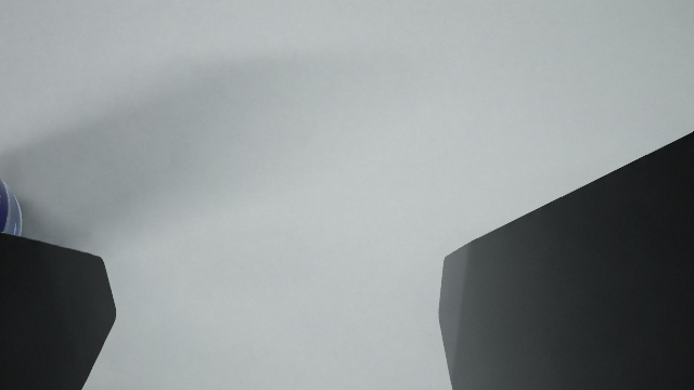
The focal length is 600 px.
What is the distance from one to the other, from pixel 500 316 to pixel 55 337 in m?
0.054

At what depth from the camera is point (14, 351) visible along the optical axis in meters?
0.066

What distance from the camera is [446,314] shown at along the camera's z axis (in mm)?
86

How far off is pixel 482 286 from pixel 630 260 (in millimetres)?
32

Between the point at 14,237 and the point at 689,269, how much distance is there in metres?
0.064

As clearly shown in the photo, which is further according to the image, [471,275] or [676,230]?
[471,275]

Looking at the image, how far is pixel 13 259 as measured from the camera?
65 millimetres

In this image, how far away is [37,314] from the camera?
2.77 inches

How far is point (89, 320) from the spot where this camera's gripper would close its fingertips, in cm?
2.6

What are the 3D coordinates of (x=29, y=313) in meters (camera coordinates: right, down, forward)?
(-0.036, 0.014, 0.069)

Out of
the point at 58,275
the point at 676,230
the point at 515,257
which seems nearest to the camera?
the point at 676,230

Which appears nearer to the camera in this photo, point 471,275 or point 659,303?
point 659,303

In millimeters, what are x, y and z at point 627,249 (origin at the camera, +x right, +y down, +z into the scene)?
(16, 3, 34)

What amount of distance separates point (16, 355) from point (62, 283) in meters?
0.012

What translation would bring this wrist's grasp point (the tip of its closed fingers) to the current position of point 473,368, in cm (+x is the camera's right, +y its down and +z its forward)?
(2.6, 0.7, -2.1)

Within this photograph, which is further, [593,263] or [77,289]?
[77,289]

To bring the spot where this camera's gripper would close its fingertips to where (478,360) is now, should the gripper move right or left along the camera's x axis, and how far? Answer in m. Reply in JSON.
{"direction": "right", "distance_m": 0.026}

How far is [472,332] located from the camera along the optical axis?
0.070m

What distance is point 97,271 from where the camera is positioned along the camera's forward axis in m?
0.087

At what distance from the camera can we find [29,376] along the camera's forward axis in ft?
0.227

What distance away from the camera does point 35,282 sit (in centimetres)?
7.0

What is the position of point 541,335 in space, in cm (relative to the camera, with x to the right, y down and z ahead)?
(1.6, 1.1, 4.8)

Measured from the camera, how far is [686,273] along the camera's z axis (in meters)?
0.029

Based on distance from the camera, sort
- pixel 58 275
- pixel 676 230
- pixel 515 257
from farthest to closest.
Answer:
pixel 58 275
pixel 515 257
pixel 676 230
